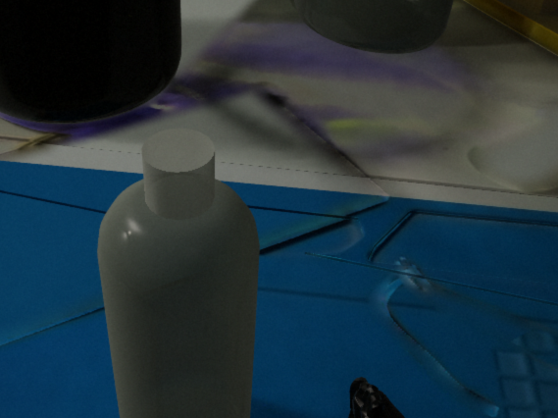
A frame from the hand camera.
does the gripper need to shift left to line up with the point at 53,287 yep
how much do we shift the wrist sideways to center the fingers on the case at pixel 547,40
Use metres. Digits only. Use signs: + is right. 0.142
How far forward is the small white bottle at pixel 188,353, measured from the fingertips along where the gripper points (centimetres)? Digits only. 0.9
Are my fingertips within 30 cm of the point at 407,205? yep
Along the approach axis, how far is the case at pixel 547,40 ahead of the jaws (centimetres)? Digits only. 18.6
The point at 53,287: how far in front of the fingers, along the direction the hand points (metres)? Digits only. 0.066
